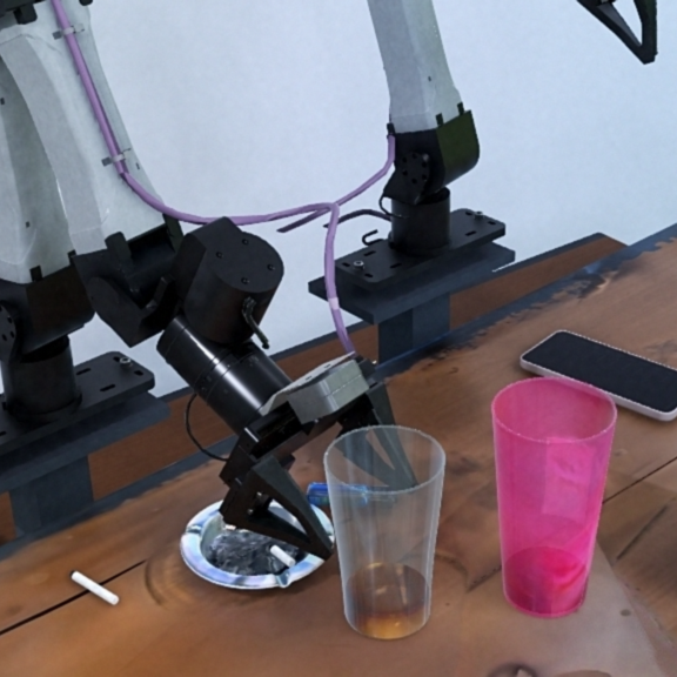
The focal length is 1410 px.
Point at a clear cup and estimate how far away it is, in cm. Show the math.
Pixel: (386, 550)
Endpoints: (384, 425), (384, 639)
Apparent size = 639 - 425 = 214 px
Physical size ~ 15.2 cm
Distance = focal length * physical size / apparent size = 1410 * 15.2 / 214 = 100.1 cm
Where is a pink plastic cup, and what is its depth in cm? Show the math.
Pixel: (545, 447)
Endpoints: (554, 377), (554, 617)
Apparent size = 617 - 377 = 240 px
Physical size ~ 17.4 cm
Distance = focal length * physical size / apparent size = 1410 * 17.4 / 240 = 102.2 cm
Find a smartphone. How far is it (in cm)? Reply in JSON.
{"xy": [656, 401], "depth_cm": 125.7}
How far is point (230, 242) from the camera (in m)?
0.98
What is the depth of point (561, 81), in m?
2.33
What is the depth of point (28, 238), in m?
1.12
